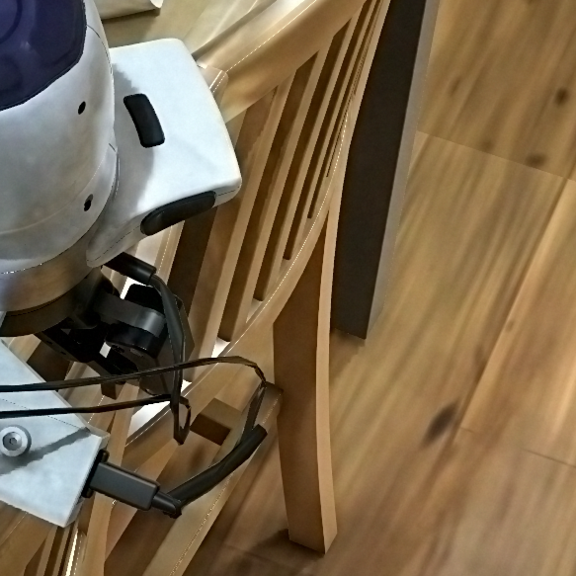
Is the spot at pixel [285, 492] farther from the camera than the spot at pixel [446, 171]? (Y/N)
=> N
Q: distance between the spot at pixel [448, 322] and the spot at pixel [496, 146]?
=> about 0.9 feet
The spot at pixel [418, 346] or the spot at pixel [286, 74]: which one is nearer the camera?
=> the spot at pixel [286, 74]
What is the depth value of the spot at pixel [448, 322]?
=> about 8.0 feet
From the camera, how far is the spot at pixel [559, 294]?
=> about 8.2 feet
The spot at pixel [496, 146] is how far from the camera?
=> about 8.6 feet
